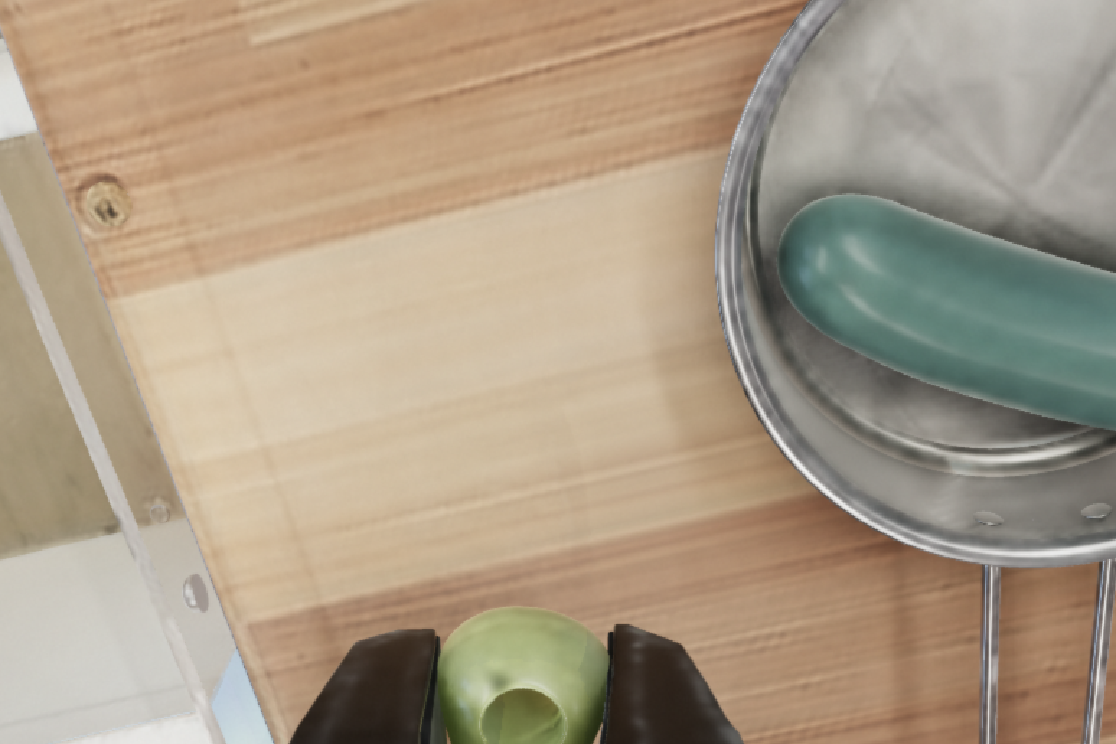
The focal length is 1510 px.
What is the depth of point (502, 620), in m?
0.195
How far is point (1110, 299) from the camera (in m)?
0.221
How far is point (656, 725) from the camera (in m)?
0.181
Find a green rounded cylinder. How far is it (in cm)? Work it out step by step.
Position in the image: (901, 299)
Endpoints: (986, 400), (1032, 249)
Apparent size = √((1032 - 986)² + (400 - 249)²) = 158 px
Physical size ≈ 2.3 cm
Distance from the camera = focal length × physical size / apparent size = 1510 × 2.3 / 158 = 22.0 cm
